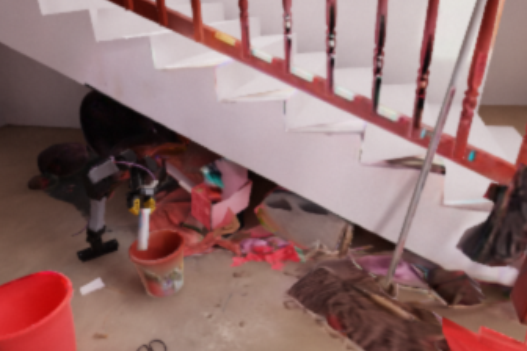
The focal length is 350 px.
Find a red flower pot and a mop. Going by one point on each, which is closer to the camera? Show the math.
Red flower pot: at (154, 267), depth ~ 137.1 cm
Mop: at (417, 350), depth ~ 111.5 cm
Comparison: 111.5 < 137.1
Closer: mop
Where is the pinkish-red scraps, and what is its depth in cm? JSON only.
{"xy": [276, 262], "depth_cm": 159.3}
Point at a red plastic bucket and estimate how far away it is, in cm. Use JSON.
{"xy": [13, 314], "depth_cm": 125.4}
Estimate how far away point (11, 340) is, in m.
1.004
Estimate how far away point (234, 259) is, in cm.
164.8
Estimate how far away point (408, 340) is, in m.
1.149
